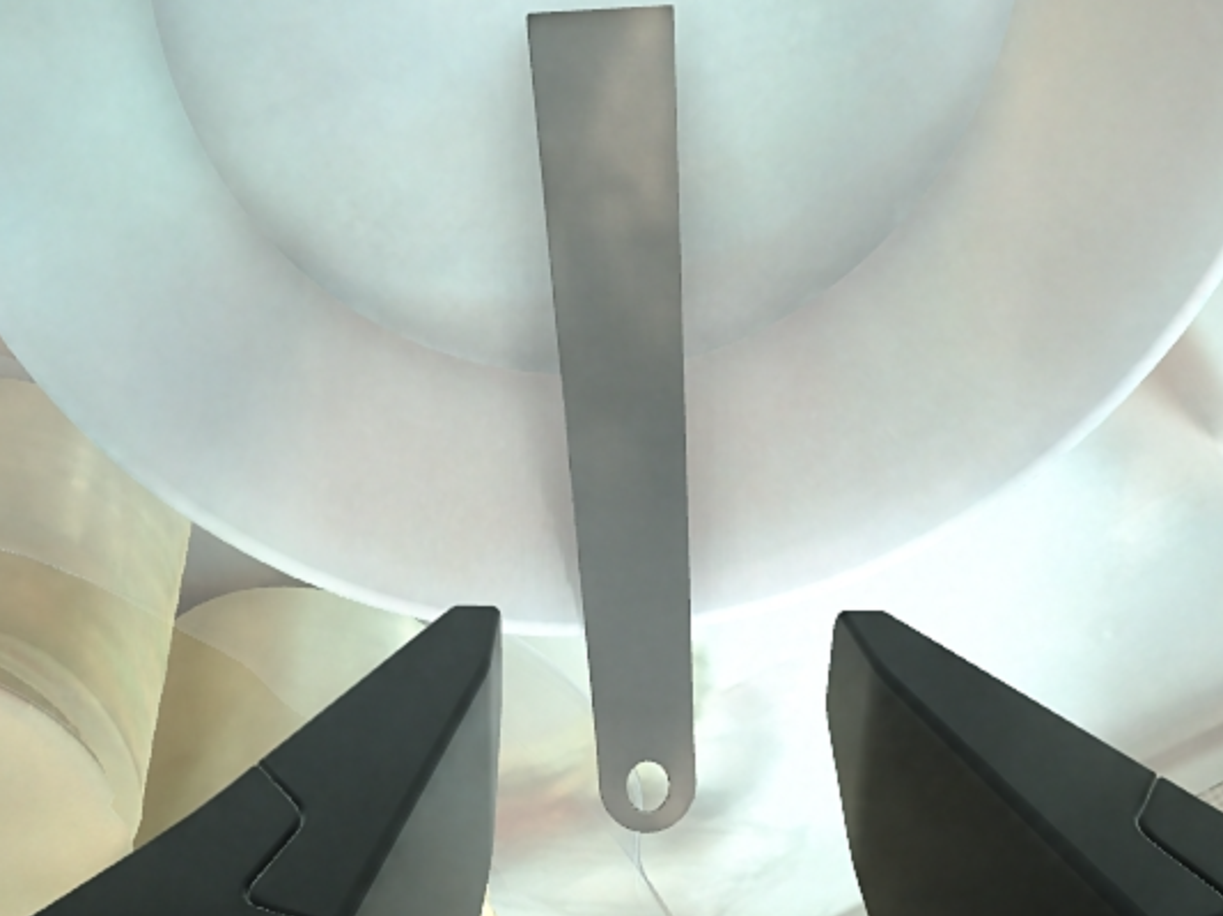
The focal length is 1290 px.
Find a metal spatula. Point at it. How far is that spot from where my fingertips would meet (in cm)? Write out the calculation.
Where the fingertips would meet: pixel (664, 665), depth ≈ 11.3 cm
Metal spatula: pixel (613, 334), depth ≈ 16.3 cm
Forward = object depth − fingertip depth = 16.3 − 11.3 = 5.0 cm
Right of the fingertips ≈ -0.3 cm
Down from the fingertips ≈ -3.5 cm
Straight-line distance = √(forward² + right² + down²) = √(5.0² + (-0.3)² + (-3.5)²) = 6.1 cm
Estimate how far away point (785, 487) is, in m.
0.174
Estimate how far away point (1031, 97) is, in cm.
16.6
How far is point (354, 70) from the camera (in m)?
0.163
